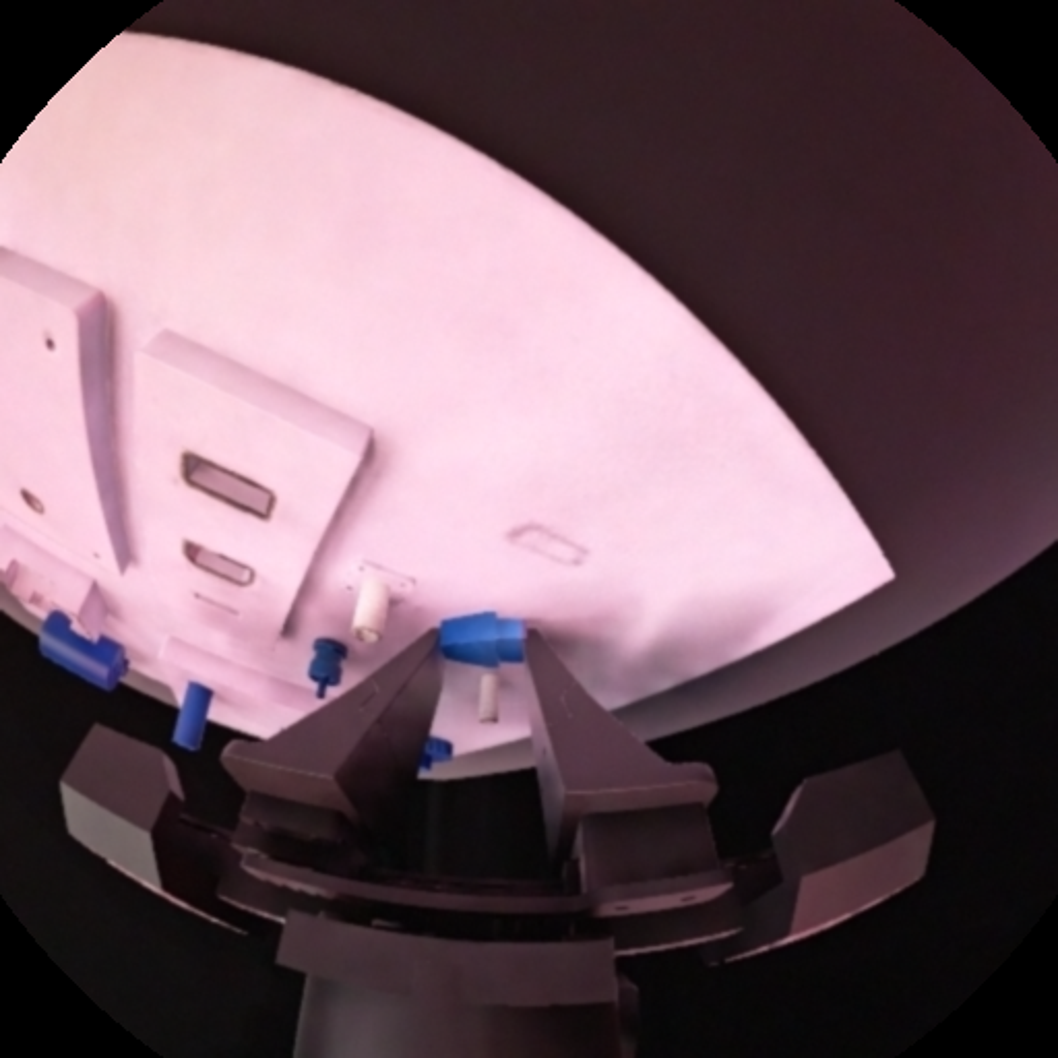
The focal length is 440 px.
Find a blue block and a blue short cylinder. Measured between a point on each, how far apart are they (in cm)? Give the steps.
Blue block: at (490, 649), depth ≈ 12.8 cm
Blue short cylinder: at (193, 707), depth ≈ 17.3 cm
Offset in the image plane ≈ 17.6 cm
Depth offset = 17.3 − 12.8 = 4.5 cm
Straight-line distance = √(offset in the image plane² + depth offset²) = √(17.6² + 4.5²) = 18.2 cm
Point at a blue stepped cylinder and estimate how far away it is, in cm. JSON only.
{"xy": [331, 651], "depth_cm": 15.0}
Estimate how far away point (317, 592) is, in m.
0.125
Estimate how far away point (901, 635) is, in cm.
17.8
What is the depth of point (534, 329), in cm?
6.4
